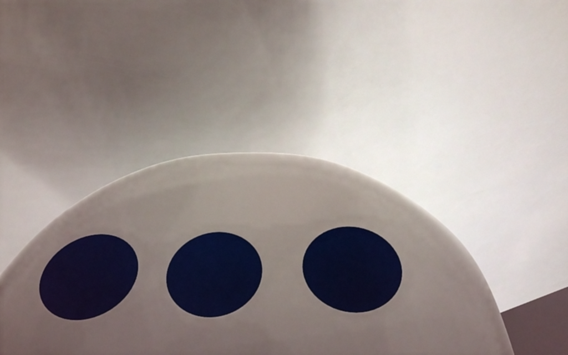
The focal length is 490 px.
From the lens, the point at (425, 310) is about three inches away.
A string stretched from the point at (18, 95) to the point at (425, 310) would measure five inches.
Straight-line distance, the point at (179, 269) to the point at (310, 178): one inch.
